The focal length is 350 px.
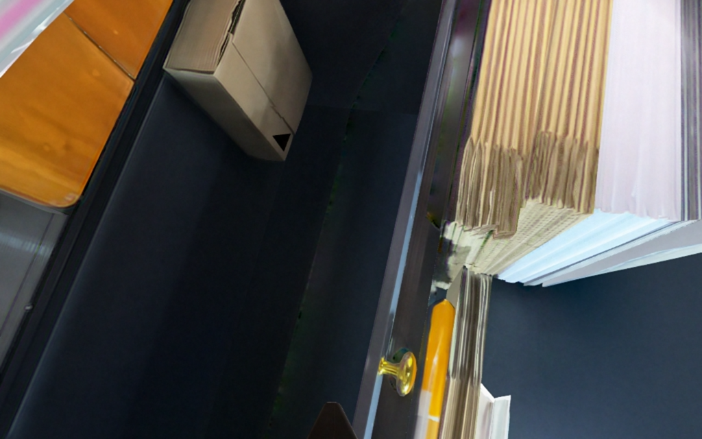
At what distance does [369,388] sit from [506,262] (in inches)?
9.72

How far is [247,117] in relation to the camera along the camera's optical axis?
1.397 ft

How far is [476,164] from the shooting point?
0.790 ft

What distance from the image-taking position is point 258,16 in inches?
15.89

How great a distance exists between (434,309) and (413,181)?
3.84 inches

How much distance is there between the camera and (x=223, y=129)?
1.580ft

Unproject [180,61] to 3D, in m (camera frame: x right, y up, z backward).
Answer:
(-0.178, 0.165, -0.370)

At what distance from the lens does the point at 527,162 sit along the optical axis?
9.17 inches

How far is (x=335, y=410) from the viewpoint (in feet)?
0.314

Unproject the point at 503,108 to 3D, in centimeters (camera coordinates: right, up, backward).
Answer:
(10.7, 7.8, -24.9)

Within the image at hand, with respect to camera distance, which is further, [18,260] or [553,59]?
[18,260]

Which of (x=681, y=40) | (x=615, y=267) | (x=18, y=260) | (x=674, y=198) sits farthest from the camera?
(x=18, y=260)

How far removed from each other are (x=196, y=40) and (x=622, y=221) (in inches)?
16.30

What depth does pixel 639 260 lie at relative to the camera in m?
0.277

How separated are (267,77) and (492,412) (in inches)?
16.66

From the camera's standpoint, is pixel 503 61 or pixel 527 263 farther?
pixel 527 263

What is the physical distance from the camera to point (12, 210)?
35.3 cm
